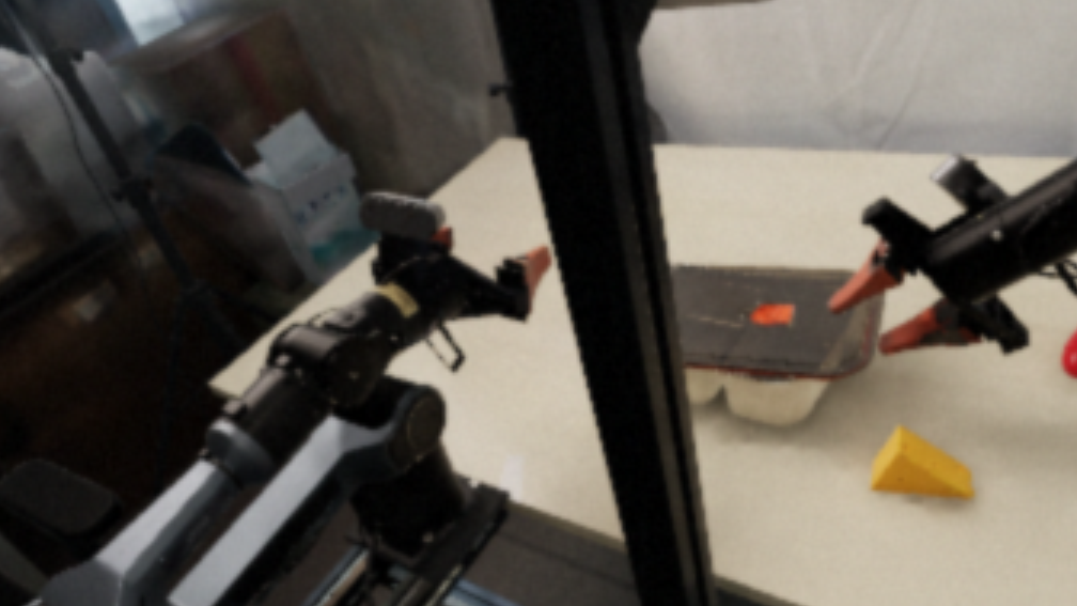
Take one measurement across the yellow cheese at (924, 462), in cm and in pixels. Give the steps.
Actual span ≈ 6.7 cm
Edge pixels: (879, 458), (964, 466)
Span in pixels = √((964 - 879)² + (466 - 458)²) = 85 px
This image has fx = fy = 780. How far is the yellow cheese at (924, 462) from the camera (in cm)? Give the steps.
Distance from the camera = focal length × actual span / span in pixels = 780 × 6.7 / 85 = 61.5 cm
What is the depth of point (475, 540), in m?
0.706
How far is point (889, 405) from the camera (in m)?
0.705
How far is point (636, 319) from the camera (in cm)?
28.5
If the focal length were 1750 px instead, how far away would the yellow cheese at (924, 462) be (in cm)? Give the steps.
Distance from the camera = focal length × actual span / span in pixels = 1750 × 6.7 / 85 = 137.9 cm
